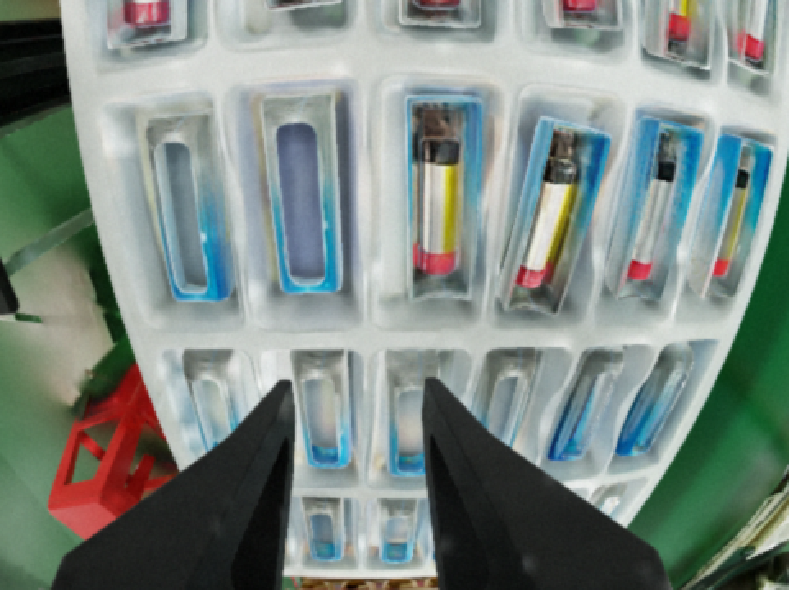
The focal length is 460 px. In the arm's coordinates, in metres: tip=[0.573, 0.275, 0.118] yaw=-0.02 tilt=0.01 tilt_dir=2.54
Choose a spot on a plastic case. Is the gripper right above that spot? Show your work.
Plastic case: pixel (294, 105)
Spot straight below the gripper: (357, 260)
Error right in the image ≈ -0.020 m
Error up in the image ≈ 0.064 m
Image right, in the arm's axes = (cos(yaw), sin(yaw)) = (cos(-0.02), sin(-0.02)) = (1.000, -0.020)
Image up, in the arm's axes = (-sin(yaw), cos(yaw)) = (0.020, 1.000)
Move = error right × image right + error up × image up = -0.020 × (1.000, -0.020) + 0.064 × (0.020, 1.000) = (-0.019, 0.064) m
Target = tip + move = (0.573, 0.275) + (-0.019, 0.064) = (0.554, 0.339) m
Distance to move = √((-0.019)² + 0.064²) = 0.067 m
Lined up (within 0.02 m)? 0.067 ≥ 0.02, so no
